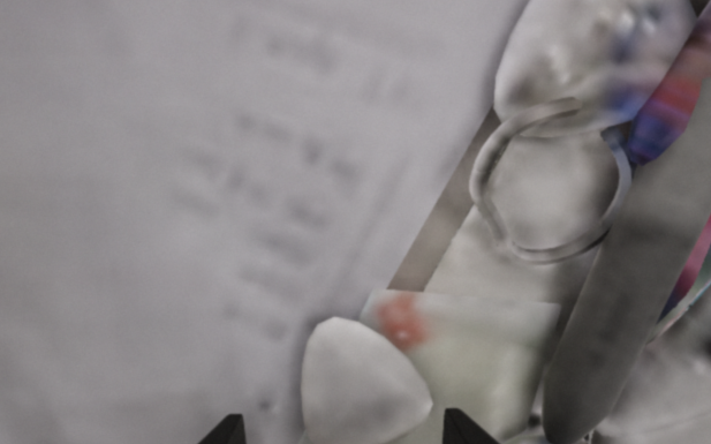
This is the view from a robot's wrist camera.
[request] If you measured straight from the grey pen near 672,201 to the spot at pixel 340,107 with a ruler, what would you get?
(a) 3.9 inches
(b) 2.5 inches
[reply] b
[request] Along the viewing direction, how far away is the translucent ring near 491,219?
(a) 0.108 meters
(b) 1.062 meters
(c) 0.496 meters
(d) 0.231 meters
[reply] a
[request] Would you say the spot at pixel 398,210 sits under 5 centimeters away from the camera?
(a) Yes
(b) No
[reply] b
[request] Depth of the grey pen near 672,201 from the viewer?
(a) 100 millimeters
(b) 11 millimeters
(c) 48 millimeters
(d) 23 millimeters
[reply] a
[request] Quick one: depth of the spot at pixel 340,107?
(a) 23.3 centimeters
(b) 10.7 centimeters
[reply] b
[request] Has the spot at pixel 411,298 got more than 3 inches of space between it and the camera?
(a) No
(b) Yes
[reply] b
